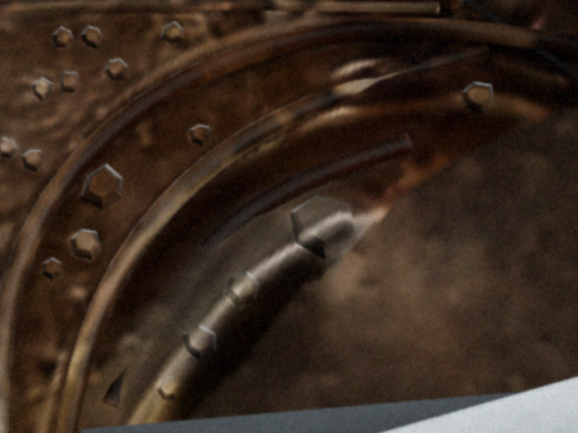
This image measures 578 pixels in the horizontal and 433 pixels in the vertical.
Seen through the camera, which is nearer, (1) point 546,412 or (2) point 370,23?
(1) point 546,412

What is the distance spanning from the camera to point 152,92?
98.2cm

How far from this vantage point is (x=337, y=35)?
3.230 feet

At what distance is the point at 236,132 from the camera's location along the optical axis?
980 mm

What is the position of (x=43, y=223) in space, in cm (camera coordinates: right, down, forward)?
(-6.7, 0.2, 97.3)

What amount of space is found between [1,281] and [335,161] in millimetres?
96

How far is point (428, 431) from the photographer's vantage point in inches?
30.82

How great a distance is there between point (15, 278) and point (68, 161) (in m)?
0.04

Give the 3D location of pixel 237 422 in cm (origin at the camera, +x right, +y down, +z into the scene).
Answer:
(-1.1, 4.5, 78.6)

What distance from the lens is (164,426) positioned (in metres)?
0.79

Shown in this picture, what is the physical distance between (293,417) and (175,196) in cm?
19.5

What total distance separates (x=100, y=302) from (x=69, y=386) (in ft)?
0.08

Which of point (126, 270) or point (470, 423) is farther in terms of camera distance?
point (126, 270)

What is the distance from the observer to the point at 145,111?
38.64 inches

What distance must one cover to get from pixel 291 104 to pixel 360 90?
0.02 meters

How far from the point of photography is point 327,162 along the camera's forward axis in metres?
0.97

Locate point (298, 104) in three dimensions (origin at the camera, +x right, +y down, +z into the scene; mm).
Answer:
(3, -31, 981)

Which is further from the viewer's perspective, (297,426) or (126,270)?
(126,270)

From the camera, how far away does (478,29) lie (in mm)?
981

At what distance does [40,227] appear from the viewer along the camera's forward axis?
97.3cm
